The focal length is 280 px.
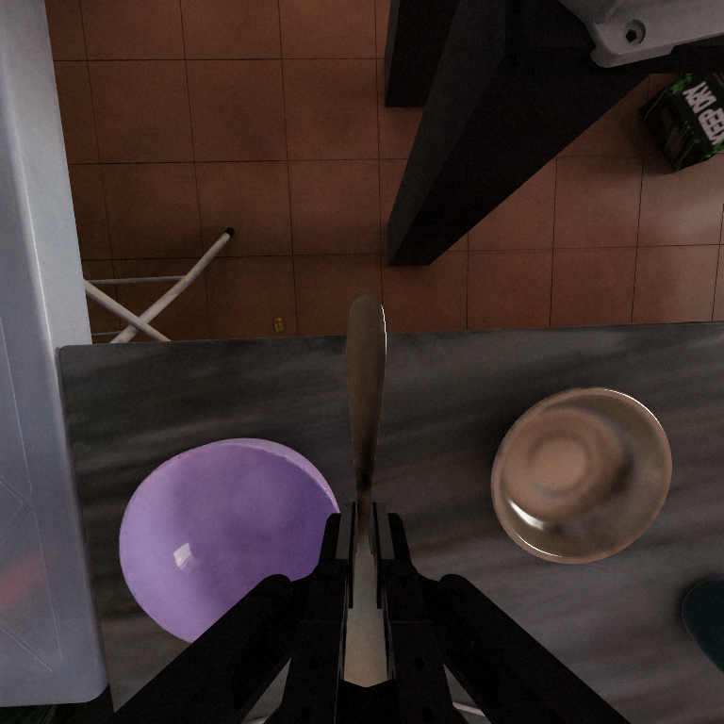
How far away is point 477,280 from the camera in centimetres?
99.0

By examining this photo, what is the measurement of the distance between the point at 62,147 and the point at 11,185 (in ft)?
0.203

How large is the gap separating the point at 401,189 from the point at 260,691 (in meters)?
0.807

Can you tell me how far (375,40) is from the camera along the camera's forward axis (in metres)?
0.898

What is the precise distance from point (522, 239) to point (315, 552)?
111.4cm

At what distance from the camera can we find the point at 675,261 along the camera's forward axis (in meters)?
1.003

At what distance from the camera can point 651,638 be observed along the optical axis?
0.942ft

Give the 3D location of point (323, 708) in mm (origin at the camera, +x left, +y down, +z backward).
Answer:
(8, 76, -62)

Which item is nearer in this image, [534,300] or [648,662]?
[648,662]

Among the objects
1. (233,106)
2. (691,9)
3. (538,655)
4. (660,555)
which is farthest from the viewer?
(233,106)

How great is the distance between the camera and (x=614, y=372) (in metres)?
0.256

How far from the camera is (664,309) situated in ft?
3.350

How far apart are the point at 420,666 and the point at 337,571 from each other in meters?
0.038

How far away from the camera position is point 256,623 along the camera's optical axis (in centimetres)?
8.4

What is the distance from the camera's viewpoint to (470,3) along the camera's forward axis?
28.2cm

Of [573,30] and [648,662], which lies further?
[648,662]

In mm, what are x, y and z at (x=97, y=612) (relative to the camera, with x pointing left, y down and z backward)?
(257, 243, -276)
